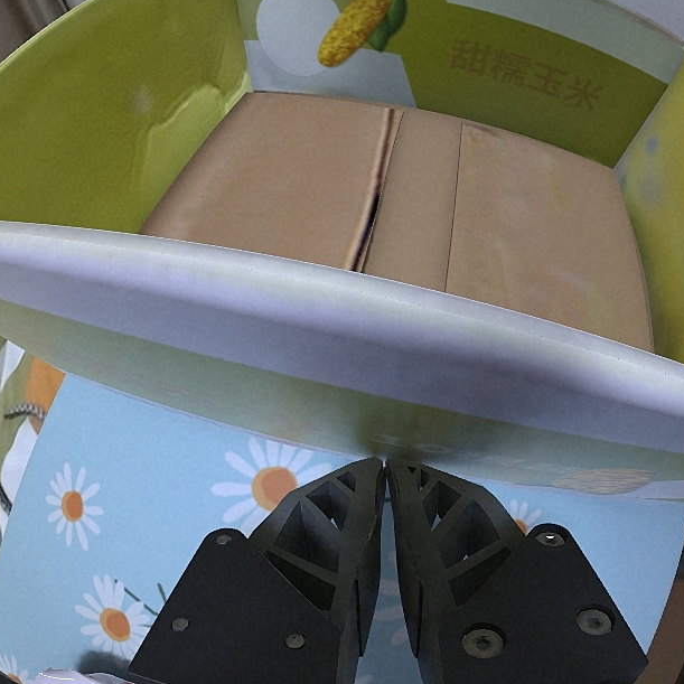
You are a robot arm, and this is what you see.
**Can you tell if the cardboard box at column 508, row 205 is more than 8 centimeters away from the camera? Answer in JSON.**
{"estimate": true}

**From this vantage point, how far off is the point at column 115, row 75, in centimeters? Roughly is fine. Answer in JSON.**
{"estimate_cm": 13}

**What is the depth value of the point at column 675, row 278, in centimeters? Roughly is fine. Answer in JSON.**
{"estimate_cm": 16}

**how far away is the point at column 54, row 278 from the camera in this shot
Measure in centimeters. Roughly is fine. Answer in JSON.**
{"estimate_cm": 4}

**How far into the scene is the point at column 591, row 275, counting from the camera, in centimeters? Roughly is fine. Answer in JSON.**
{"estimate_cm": 18}

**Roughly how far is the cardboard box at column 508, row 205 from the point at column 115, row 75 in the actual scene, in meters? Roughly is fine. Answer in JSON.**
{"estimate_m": 0.22}

